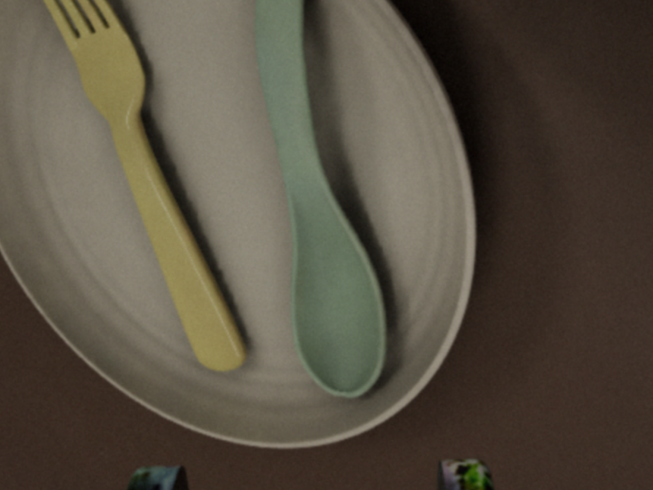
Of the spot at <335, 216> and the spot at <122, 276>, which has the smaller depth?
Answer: spot at <335, 216>
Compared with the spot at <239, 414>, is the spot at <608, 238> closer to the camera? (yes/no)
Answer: yes
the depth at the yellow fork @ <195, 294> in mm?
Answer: 266
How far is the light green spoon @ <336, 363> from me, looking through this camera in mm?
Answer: 250
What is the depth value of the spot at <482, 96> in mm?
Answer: 202
